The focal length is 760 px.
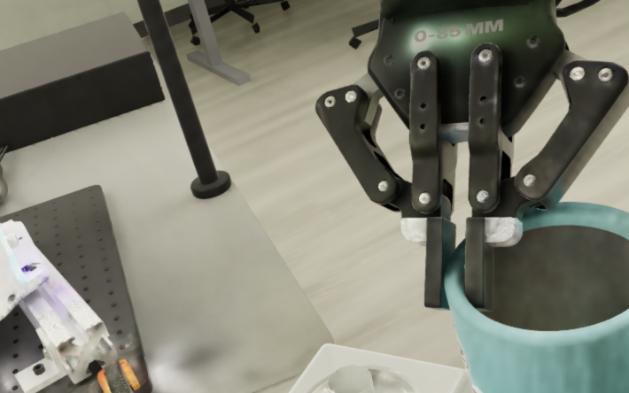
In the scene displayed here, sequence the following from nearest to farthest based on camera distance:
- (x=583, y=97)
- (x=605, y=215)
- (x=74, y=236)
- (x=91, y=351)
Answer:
(x=583, y=97) → (x=605, y=215) → (x=91, y=351) → (x=74, y=236)

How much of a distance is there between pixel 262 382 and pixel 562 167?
1.307 feet

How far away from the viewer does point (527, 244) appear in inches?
13.47

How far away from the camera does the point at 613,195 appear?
208.6 centimetres

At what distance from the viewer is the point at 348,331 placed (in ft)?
6.028

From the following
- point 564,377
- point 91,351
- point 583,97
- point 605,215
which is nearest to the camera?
point 564,377

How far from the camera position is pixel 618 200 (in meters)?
2.059

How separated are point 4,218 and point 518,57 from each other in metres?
0.841

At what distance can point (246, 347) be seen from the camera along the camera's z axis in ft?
2.223

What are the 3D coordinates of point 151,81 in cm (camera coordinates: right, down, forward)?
(-27.5, -19.4, 128.2)

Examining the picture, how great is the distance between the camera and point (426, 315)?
1825mm

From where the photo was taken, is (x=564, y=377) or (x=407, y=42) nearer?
(x=564, y=377)

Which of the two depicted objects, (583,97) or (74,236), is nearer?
(583,97)

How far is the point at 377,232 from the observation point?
2192mm

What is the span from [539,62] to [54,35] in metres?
1.377

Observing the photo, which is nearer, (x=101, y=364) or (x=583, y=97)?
(x=583, y=97)

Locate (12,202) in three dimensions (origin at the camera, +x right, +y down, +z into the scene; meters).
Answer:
(-0.431, 0.008, 1.067)

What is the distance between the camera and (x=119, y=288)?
78.2cm

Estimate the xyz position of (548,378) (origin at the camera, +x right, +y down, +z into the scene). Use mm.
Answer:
(85, 66, 282)

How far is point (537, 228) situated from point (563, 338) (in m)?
0.077

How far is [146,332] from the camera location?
728 mm

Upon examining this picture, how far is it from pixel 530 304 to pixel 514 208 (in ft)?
0.228

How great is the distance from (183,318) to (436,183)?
470mm
